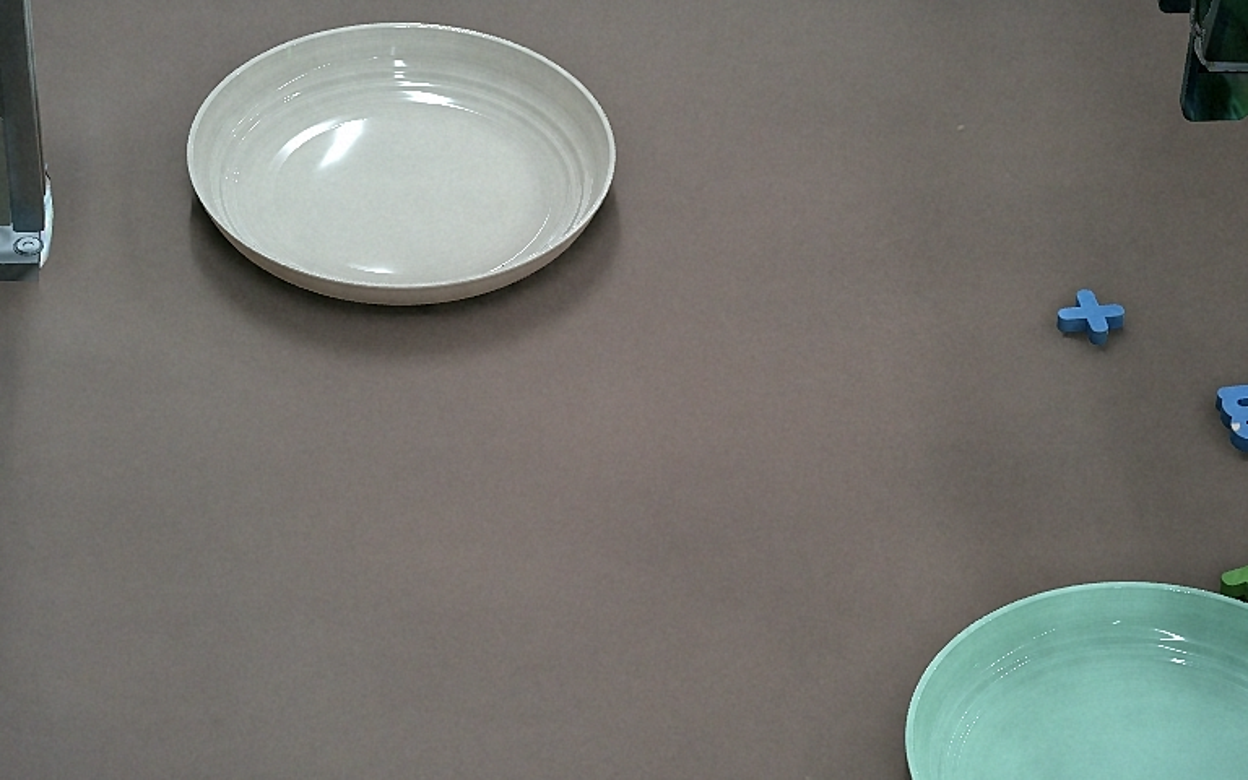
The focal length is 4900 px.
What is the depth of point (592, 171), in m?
2.287
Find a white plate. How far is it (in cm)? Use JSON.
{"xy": [335, 130], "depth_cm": 232.0}
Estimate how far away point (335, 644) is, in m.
2.061
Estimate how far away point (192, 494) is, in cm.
213.0
